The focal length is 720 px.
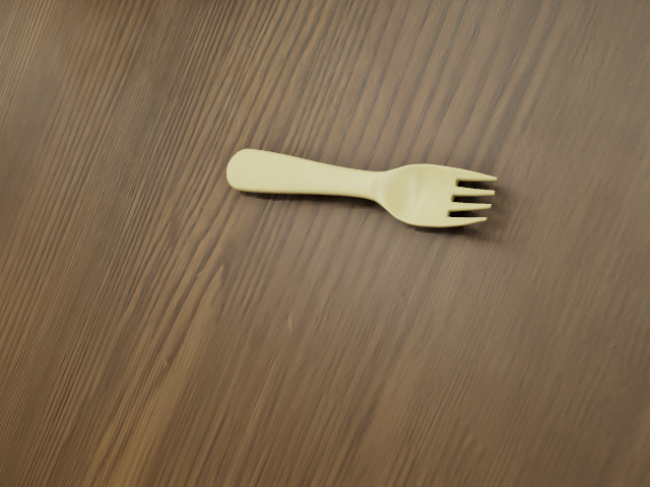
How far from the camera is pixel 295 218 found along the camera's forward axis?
334mm

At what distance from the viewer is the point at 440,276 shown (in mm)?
275

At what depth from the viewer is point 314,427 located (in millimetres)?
297

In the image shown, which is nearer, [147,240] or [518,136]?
[518,136]

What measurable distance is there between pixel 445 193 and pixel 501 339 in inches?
2.38

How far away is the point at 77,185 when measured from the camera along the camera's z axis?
1.551ft

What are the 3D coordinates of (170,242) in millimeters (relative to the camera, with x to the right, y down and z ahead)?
(-85, 0, 392)

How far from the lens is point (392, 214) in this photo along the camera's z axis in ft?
0.94

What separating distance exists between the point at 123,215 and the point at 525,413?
0.28 metres

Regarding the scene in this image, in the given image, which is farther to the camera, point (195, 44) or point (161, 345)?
point (195, 44)

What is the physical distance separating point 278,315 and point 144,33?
23.7 centimetres

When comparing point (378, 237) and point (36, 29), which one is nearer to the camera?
point (378, 237)

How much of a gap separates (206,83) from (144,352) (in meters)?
0.15

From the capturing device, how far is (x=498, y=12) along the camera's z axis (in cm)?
28.7

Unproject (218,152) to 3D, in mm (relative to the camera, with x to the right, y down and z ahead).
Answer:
(-57, -48, 383)

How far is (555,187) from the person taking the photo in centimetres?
25.3

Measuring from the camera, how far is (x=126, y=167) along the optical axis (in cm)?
43.9

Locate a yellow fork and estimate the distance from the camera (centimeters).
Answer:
[277,172], 33.5 centimeters
